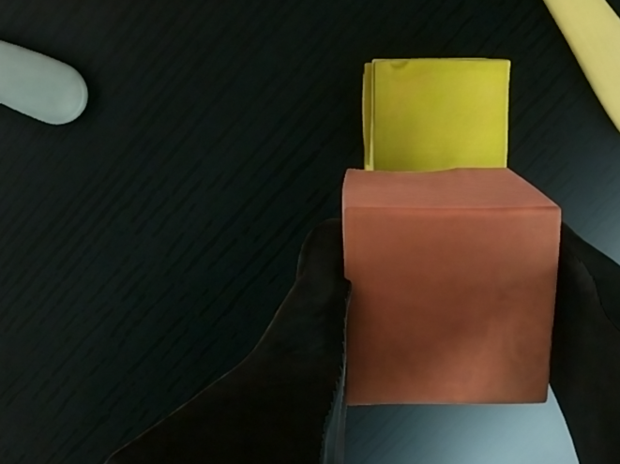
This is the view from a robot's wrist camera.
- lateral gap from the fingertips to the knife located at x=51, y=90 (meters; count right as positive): -0.12
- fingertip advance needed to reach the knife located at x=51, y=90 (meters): 0.10
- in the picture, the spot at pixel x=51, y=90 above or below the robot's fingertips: above
